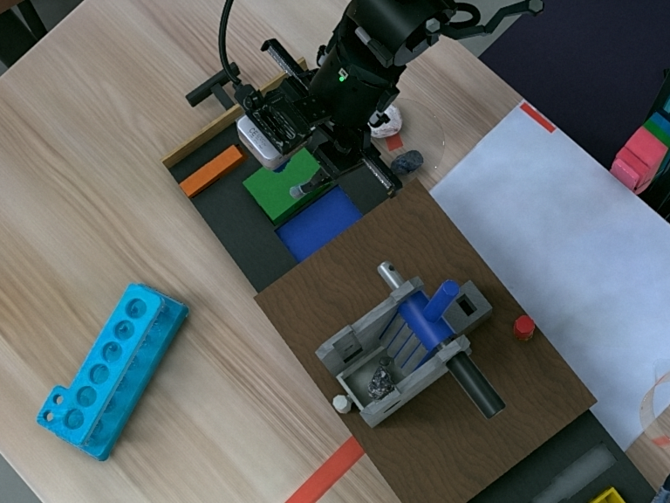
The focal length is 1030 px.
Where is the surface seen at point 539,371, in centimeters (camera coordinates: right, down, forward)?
(17.3, 10.1, 86.4)

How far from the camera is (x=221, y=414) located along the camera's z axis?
96.4 centimetres

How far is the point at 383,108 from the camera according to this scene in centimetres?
79.2

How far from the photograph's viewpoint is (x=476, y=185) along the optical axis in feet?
3.254

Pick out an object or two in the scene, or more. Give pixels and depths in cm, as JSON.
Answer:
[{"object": "blue test tube rack", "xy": [123, 359], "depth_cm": 91.3}, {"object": "shaft", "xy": [455, 366], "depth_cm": 77.8}, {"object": "dark grey mineral", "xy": [385, 386], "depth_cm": 85.4}, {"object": "orange block", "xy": [217, 171], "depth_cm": 99.6}]

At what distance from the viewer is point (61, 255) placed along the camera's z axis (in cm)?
102.2

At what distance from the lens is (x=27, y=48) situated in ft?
4.402

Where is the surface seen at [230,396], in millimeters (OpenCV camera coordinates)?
(-98, 136, 967)

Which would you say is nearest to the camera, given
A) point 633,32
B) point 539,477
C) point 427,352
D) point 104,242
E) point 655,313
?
point 427,352

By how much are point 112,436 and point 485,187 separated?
16.71 inches

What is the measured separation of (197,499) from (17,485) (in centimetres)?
89.8

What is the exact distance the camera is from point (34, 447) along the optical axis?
97.5 centimetres

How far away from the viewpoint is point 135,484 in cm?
95.6

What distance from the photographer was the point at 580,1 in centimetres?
127.0

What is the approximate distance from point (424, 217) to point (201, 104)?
282mm

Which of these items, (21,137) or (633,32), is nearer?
(21,137)

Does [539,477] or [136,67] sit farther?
[136,67]

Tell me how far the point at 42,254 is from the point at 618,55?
717mm
